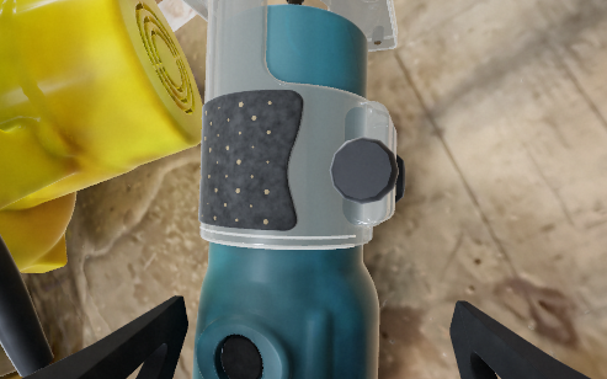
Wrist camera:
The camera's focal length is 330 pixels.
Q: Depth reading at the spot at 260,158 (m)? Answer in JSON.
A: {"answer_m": 0.101}
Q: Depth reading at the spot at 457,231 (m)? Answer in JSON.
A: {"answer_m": 0.148}
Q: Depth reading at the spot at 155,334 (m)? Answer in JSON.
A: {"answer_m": 0.093}
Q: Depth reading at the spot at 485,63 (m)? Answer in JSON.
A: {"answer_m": 0.148}
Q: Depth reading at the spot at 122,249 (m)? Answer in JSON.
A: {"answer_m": 0.216}
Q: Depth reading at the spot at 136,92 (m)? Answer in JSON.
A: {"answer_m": 0.125}
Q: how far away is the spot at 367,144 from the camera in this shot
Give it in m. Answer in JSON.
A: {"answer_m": 0.098}
